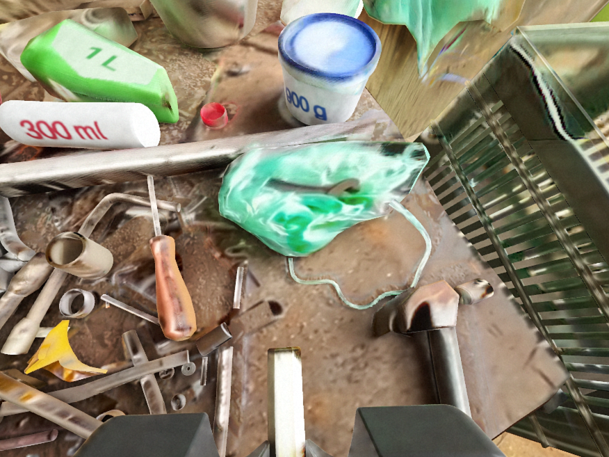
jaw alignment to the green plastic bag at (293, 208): Right 1.0 cm, up 13.2 cm.
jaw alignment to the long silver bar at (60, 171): Left 24.5 cm, up 17.2 cm.
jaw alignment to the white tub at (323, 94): Right 4.9 cm, up 26.7 cm.
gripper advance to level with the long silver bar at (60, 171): 16.3 cm.
